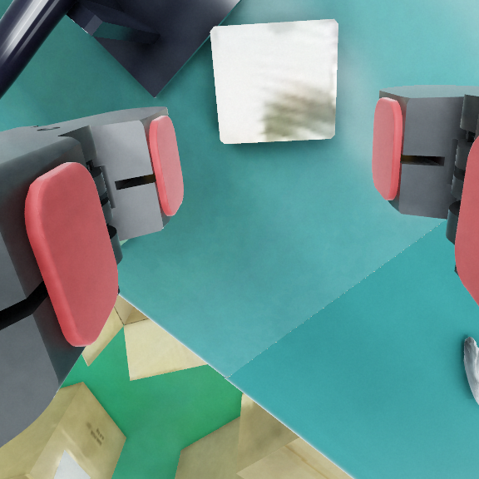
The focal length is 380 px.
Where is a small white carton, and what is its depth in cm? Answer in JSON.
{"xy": [259, 88], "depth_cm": 18.8}
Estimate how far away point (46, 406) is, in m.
0.07
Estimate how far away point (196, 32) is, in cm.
19.3
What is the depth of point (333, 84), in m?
0.19
